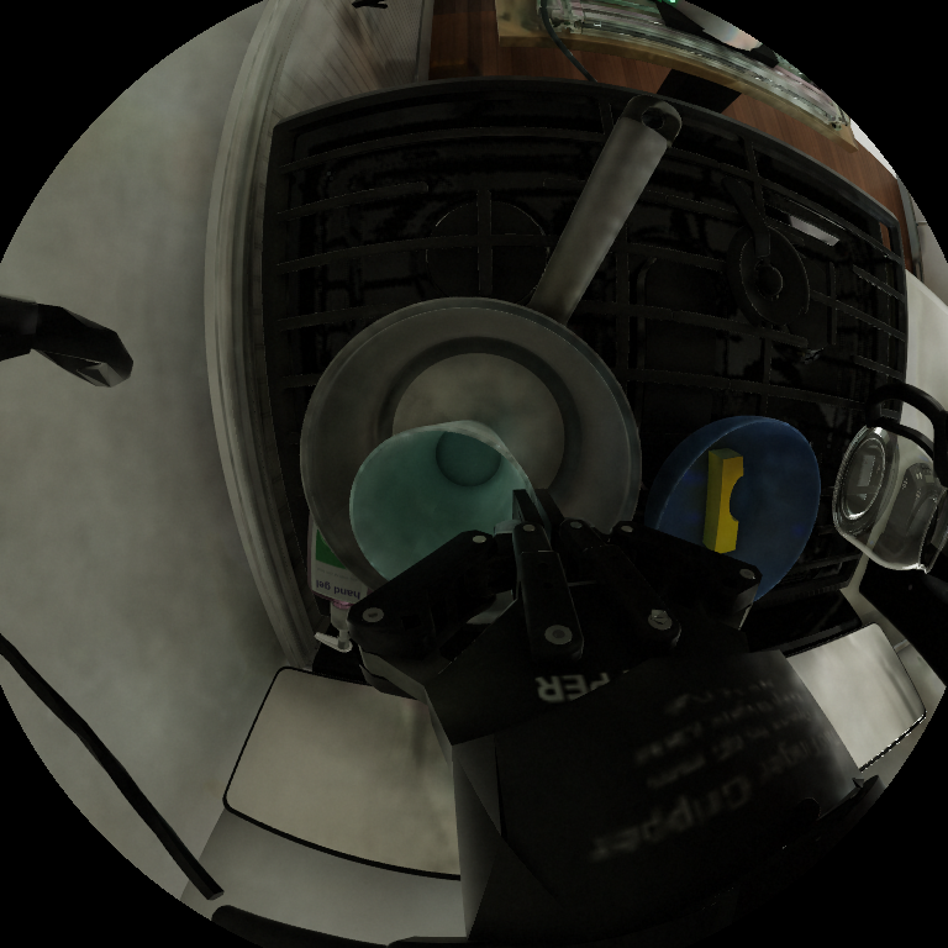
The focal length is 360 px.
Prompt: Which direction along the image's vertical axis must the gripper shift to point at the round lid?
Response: Up

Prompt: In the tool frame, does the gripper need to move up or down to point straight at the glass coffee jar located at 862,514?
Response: Down

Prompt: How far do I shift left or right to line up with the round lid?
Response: Right: 8.4 inches

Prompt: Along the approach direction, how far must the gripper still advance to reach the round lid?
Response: 3.1 inches

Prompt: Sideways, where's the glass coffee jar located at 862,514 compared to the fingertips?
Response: Right: 14.5 inches

